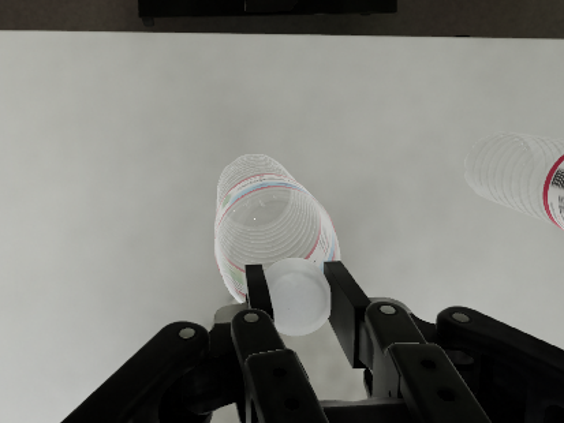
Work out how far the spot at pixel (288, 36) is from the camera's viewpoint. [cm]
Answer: 33.2 cm
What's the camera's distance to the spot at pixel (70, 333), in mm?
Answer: 383 mm
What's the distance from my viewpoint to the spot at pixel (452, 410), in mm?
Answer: 83 mm
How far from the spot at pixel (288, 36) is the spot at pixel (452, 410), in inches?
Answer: 12.3 in
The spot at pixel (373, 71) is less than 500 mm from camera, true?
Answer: Yes
